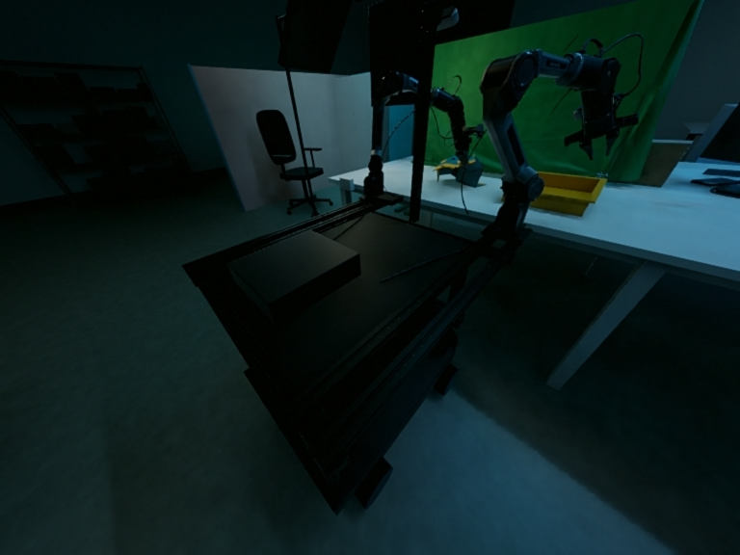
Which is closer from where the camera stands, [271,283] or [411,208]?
[271,283]

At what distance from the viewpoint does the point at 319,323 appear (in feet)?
1.639

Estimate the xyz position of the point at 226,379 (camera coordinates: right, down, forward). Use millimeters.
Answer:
(-733, 521, 1163)

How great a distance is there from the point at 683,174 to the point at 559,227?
1.128m

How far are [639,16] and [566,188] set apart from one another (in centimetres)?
57.6

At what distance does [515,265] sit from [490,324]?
2.512ft

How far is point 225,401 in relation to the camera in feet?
3.521

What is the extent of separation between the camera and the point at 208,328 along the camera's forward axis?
57.05 inches

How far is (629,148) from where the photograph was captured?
3.189ft

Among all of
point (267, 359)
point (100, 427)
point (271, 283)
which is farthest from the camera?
point (100, 427)

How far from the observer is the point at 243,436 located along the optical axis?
37.46 inches

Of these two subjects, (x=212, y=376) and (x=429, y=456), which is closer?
(x=429, y=456)

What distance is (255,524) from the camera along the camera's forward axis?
747 millimetres

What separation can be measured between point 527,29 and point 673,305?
5.977 ft

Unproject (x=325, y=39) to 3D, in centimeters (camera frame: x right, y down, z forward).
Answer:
(-24.2, -128.5, 122.3)

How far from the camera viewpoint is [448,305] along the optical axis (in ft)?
1.615

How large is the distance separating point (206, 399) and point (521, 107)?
83.05 inches

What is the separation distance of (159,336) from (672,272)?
2326mm

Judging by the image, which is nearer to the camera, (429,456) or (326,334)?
(326,334)

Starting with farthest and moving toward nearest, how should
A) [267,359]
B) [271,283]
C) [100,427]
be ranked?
1. [100,427]
2. [271,283]
3. [267,359]

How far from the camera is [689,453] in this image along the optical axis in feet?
2.783

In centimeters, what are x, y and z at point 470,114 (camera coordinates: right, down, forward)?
(57.7, -93.6, 130.0)

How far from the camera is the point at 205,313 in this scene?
5.106 feet
